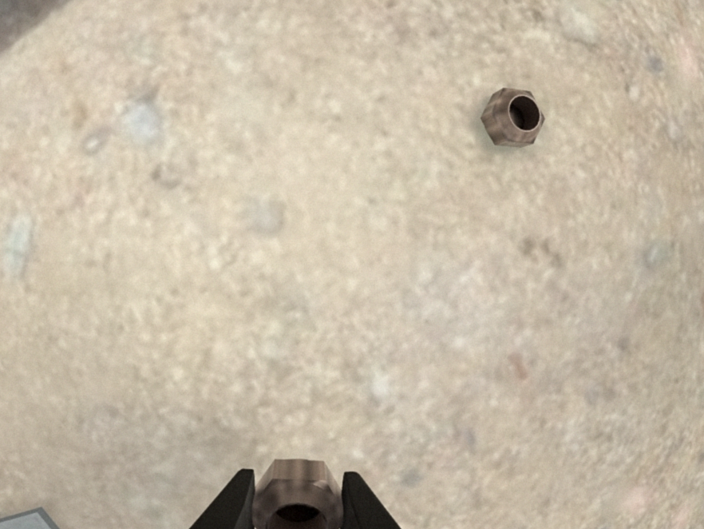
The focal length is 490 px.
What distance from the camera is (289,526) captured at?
10.0 centimetres

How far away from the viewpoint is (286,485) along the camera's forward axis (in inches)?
3.69

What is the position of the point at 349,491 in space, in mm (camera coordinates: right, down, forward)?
(0, 44, 89)

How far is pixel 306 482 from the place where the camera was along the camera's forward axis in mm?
95

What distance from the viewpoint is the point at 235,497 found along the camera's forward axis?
0.082 metres

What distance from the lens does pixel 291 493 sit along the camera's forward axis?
0.303ft

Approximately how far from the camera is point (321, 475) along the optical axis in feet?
0.321

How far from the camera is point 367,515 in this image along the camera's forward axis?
0.078 metres

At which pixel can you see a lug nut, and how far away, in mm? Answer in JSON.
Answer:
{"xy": [308, 495], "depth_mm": 92}

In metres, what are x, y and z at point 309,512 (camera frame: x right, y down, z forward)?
(-0.009, 0.057, 0.103)

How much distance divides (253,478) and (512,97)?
14.0 centimetres

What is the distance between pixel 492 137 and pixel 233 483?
14.0 cm

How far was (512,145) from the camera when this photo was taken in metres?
0.167
